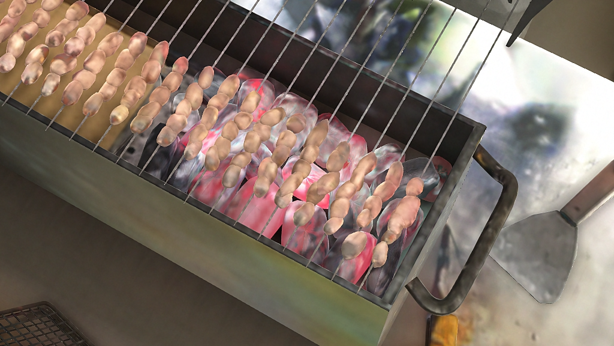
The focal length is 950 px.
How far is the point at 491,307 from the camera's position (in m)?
1.021

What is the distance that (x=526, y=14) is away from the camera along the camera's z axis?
787 millimetres

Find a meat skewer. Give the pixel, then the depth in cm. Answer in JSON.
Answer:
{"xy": [209, 116], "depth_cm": 81.0}

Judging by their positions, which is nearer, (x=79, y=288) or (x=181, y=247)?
(x=181, y=247)

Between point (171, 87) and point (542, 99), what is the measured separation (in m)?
0.494

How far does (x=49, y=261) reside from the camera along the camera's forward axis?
103.3 centimetres

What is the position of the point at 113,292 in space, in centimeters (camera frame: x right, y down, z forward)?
(-20.8, 12.8, 102.1)

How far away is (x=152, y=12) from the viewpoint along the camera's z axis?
3.186 feet

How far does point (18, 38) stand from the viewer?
0.840m

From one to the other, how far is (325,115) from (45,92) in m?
0.260

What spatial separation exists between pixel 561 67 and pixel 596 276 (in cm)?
25.9

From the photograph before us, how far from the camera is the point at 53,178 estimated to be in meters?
0.993

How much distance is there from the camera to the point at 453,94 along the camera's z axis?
1.123m

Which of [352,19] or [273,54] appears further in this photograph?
[352,19]

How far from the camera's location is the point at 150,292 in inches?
40.21

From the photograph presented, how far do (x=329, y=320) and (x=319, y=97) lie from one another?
217 millimetres

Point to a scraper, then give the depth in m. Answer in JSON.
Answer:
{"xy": [547, 249], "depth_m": 1.042}

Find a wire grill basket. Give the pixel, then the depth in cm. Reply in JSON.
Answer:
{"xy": [72, 327], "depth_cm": 99.1}

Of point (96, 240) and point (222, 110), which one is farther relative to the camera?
point (96, 240)

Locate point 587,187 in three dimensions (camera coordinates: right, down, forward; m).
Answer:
(0.312, 0.016, 1.059)
